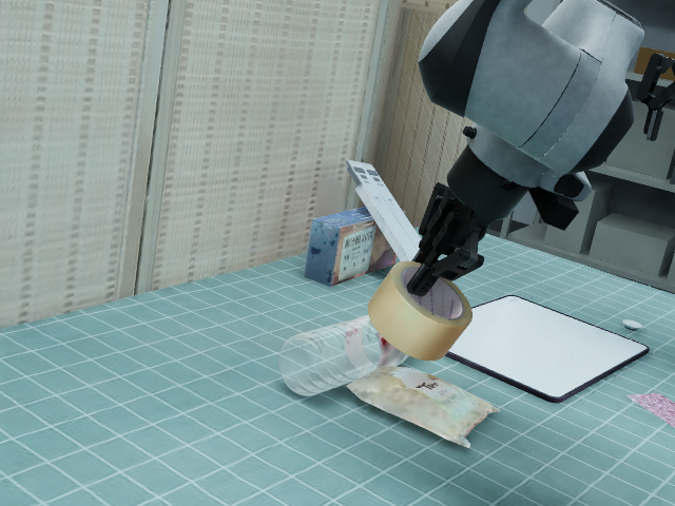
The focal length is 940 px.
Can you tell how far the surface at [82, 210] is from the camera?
From where the picture was taken, the surface at [82, 210] is about 1.088 metres away.

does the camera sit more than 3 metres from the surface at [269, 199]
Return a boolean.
False

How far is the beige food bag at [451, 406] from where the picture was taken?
In this image, the depth of the beige food bag at [451, 406] is roughly 0.966 metres.

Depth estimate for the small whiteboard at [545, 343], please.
The distance between the lens and the small whiteboard at [545, 343] is 1.251 metres.

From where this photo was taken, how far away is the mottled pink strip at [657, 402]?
Relative to the camera, the mottled pink strip at [657, 402] sits at a depth of 1.138 metres.

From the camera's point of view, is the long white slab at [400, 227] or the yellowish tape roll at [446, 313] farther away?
As for the yellowish tape roll at [446, 313] and the long white slab at [400, 227], the farther away is the long white slab.

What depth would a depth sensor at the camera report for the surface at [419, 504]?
From the lens, the surface at [419, 504] is about 0.822 metres away.

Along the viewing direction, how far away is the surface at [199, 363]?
The distance between the camera and the surface at [199, 363] comes out to 1.022 metres.

